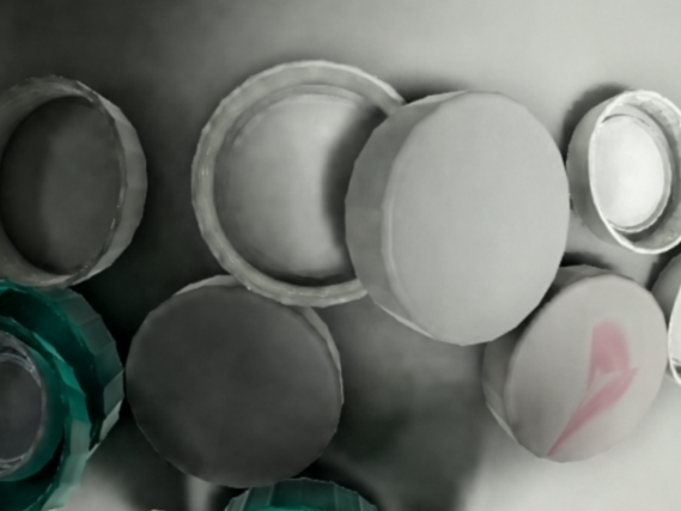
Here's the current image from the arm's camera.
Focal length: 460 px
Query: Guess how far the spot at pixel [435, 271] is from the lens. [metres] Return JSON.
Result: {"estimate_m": 0.063}
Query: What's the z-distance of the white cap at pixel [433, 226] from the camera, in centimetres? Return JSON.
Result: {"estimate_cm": 6.2}
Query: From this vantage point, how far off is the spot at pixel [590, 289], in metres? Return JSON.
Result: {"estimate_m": 0.076}
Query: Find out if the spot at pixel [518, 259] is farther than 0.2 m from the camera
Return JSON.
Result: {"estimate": false}
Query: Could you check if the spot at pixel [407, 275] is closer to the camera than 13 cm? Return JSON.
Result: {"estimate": true}
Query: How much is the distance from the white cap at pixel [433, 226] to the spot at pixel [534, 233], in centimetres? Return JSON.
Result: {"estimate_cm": 2.1}
